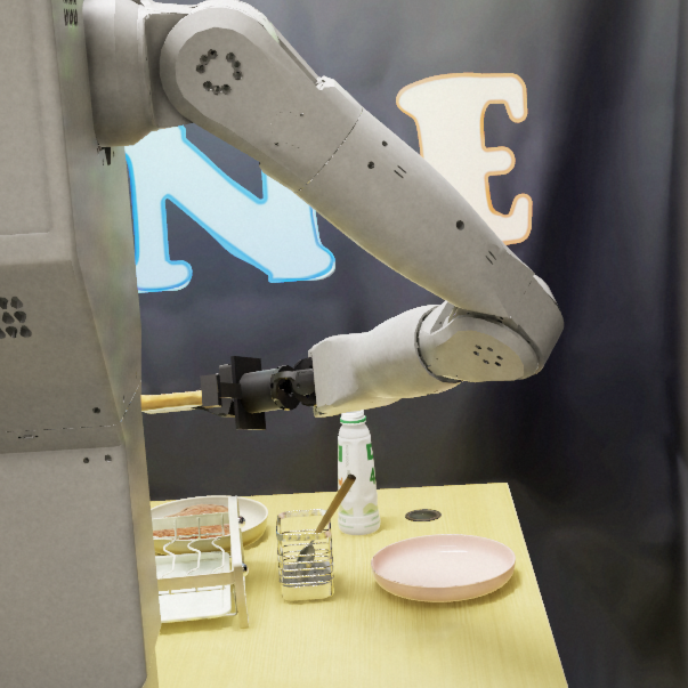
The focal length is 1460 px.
Prompt: How far away does the metal wire basket at x=320, y=577 sit from the point where this was shot?
Response: approximately 2.10 meters

Prompt: Which is closer: the pink plate at x=421, y=574, the spot at pixel x=85, y=306?
Response: the spot at pixel x=85, y=306

Prompt: How far does the dish rack at x=203, y=579 lie from the point of view of this shot?
Response: approximately 1.95 meters

Prompt: Which is nearer to us in this shot, the spot at pixel x=19, y=549 or the spot at pixel x=211, y=399?
Response: the spot at pixel x=19, y=549

